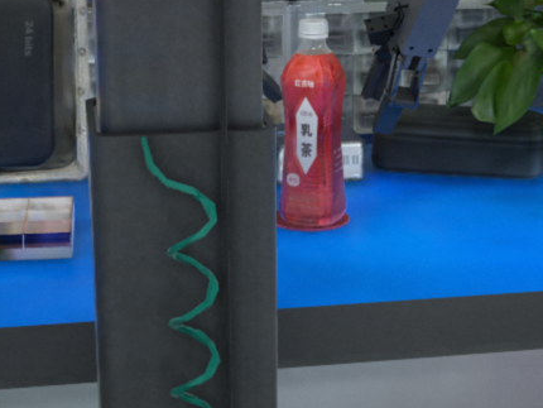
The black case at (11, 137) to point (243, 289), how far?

approximately 68.4 cm

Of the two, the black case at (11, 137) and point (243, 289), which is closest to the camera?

point (243, 289)

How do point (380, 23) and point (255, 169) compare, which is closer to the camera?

point (255, 169)

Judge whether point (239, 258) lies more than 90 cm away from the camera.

yes

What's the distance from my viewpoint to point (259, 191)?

approximately 108.5 cm

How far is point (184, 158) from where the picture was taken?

approximately 107.0 cm

